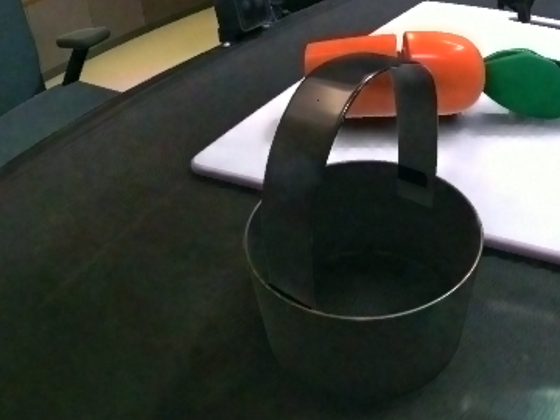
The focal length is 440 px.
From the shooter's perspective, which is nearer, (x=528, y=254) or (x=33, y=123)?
(x=528, y=254)

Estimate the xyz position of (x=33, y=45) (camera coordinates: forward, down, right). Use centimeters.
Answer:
(90.4, -38.2, -60.5)

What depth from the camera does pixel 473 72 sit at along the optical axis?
165mm

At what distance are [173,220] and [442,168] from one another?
4.20 inches

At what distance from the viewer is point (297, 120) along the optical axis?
0.070 m

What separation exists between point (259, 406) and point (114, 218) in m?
0.106

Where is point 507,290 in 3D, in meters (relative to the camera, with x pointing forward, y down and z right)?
(0.118, 0.025, 0.068)

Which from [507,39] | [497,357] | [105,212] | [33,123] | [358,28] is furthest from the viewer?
[33,123]

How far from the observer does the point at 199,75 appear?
30.1 centimetres

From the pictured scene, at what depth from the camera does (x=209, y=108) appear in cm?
25.1

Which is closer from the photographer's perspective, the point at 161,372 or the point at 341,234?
the point at 161,372

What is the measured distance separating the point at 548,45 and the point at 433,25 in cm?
9.9

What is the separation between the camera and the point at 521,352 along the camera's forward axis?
3.96 inches

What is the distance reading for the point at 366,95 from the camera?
0.178 m

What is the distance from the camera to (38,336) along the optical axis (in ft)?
0.422

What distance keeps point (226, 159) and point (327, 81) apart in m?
0.122

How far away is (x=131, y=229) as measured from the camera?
16.8 centimetres
